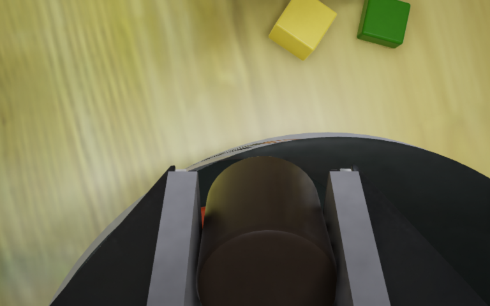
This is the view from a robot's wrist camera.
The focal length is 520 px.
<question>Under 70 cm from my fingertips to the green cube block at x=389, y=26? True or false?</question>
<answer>True.</answer>
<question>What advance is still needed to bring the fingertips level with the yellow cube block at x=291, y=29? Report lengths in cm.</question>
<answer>23.3 cm.</answer>
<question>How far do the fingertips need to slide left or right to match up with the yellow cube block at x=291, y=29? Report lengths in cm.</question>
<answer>Right: 2.7 cm.</answer>
